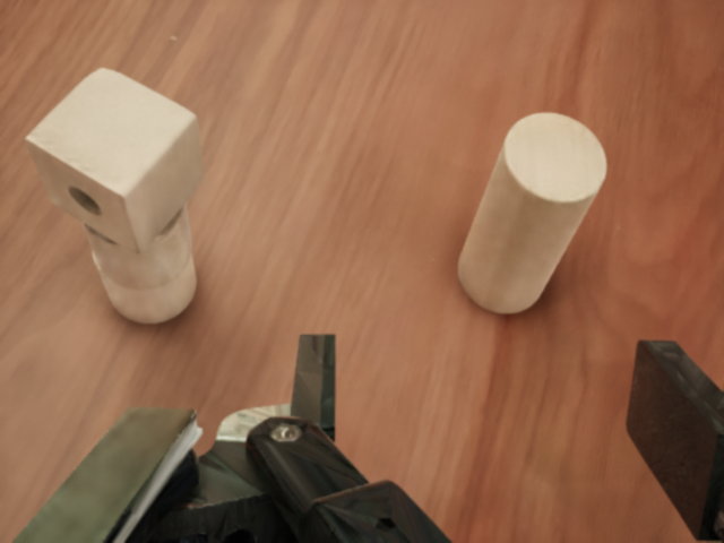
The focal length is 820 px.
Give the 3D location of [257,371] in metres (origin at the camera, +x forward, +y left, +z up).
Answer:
(0.265, 0.034, -0.033)

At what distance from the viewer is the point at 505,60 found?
1.092 ft

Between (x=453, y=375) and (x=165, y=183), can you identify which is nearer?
(x=165, y=183)

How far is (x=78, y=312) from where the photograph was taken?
0.876 feet

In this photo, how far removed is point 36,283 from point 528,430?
0.555ft

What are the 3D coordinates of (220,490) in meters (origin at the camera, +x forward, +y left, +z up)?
(0.115, 0.020, -0.031)

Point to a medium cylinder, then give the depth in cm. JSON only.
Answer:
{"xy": [177, 247], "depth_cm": 22.9}

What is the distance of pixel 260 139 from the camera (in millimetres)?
303

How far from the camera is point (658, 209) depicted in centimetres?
31.0

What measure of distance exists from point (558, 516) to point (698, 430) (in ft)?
0.43

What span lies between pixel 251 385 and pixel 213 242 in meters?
0.05

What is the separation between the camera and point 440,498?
0.25m

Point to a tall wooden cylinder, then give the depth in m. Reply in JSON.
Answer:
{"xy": [528, 187], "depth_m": 0.234}

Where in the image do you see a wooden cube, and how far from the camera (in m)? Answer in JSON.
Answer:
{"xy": [155, 157], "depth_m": 0.190}

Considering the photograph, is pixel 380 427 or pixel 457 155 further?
pixel 457 155

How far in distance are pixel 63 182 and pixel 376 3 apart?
184mm

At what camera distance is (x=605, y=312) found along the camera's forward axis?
289 mm

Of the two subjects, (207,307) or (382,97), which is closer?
(207,307)

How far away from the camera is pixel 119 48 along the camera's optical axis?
31.4 centimetres

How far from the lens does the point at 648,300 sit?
293 mm
